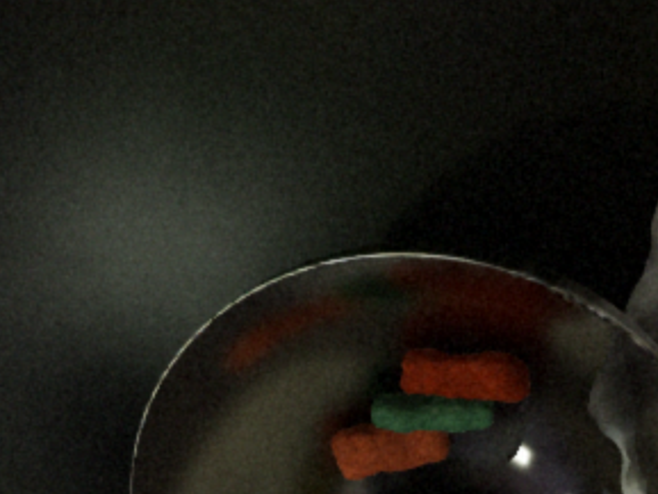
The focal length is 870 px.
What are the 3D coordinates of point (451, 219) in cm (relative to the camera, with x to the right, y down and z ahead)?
(3.0, -0.6, 20.9)

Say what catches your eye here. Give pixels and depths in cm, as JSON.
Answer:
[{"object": "red cylinder", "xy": [506, 379], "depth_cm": 20.3}, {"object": "orange cylinder", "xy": [360, 454], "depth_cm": 21.5}]

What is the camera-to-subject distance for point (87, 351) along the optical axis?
24.9cm

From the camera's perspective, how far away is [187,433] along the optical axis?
19.5 cm

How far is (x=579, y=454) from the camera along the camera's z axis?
20.6cm

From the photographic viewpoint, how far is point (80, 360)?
25.1 centimetres

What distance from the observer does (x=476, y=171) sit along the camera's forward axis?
0.669ft

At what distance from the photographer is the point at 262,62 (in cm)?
21.3

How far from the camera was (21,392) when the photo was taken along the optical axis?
0.26m

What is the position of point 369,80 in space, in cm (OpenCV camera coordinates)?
(1.0, -3.8, 20.6)

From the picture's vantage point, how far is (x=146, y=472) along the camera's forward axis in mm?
185
